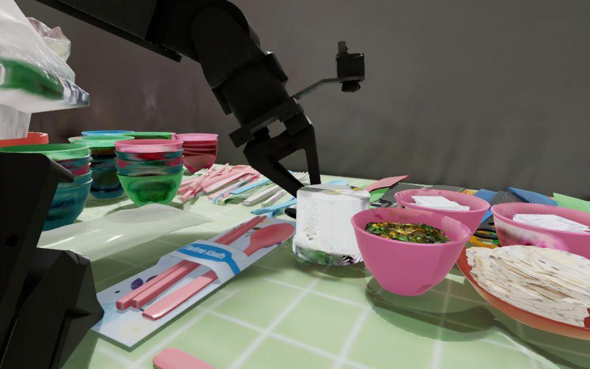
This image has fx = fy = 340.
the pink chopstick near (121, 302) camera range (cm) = 19.8
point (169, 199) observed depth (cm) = 40.9
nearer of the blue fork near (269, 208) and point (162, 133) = blue fork near (269, 208)
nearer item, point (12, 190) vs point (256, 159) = point (12, 190)
